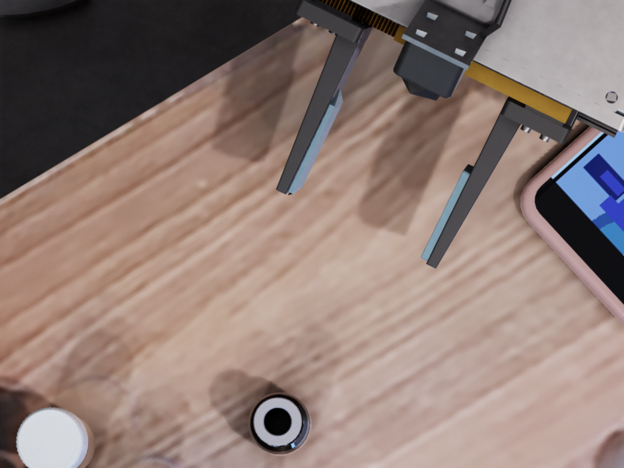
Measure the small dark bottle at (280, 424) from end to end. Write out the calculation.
Physical span ≈ 2.7 cm
Opposite edges: (257, 401), (302, 446)
Span in pixels = √((302 - 257)² + (446 - 401)²) = 64 px
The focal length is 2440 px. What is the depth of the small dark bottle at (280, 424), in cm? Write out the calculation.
Depth = focal length · physical span / span in pixels = 2440 · 2.7 / 64 = 102.9 cm
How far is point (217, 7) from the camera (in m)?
1.36
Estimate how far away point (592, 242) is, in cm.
100.2
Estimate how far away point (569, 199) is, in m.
1.00
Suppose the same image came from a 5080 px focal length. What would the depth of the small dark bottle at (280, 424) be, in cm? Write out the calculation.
Depth = focal length · physical span / span in pixels = 5080 · 2.7 / 64 = 214.3 cm
